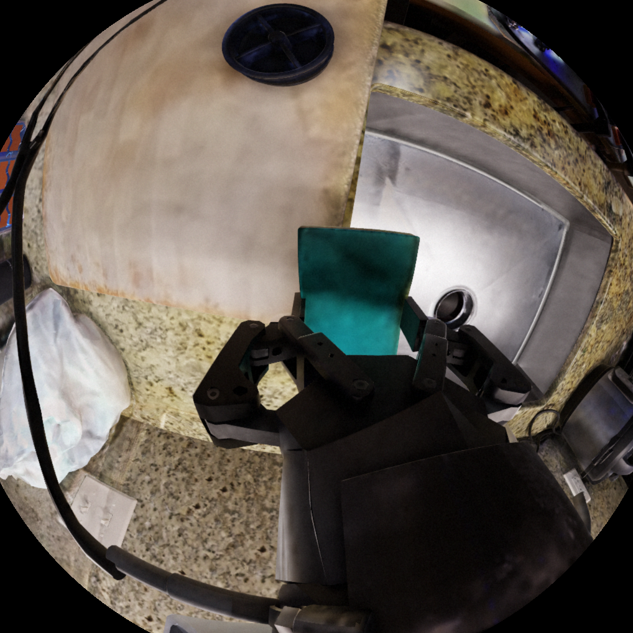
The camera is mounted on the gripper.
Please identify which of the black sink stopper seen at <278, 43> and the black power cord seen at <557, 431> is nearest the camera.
black sink stopper
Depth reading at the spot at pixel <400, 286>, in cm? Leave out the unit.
15.5
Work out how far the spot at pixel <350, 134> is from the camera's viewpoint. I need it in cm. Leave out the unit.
14.6
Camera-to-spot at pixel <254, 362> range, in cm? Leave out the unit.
12.2
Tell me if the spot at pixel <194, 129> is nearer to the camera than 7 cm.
no
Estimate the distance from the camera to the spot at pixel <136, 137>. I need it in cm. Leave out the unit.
13.3
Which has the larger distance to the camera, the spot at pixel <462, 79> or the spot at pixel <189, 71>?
spot at pixel <462, 79>
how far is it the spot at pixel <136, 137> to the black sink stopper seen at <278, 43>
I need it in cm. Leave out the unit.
14.2
